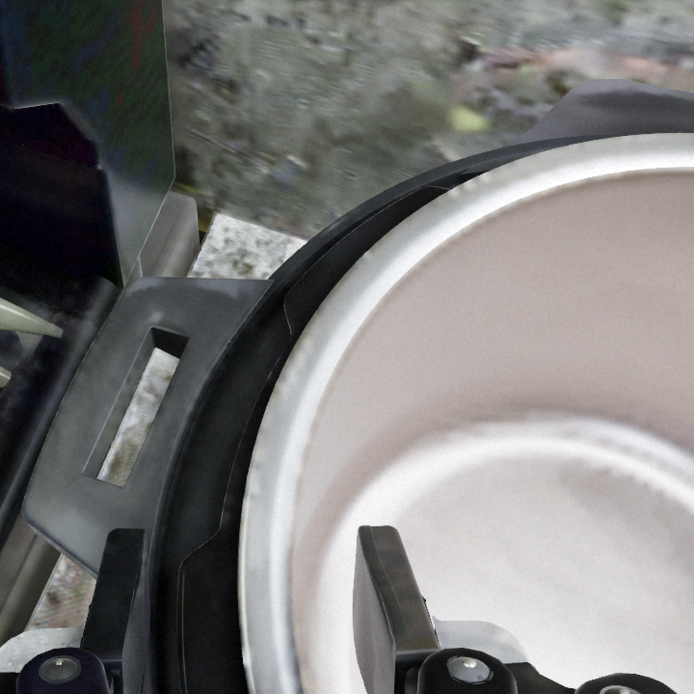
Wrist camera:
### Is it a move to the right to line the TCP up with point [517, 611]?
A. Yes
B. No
A. Yes

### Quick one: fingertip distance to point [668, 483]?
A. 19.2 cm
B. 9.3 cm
A. 19.2 cm

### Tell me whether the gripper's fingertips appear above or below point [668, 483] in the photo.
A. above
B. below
B. below

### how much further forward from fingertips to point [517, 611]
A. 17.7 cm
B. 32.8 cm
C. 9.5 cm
C. 9.5 cm

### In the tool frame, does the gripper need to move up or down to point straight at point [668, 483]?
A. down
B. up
A. down

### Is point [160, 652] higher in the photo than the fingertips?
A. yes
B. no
B. no

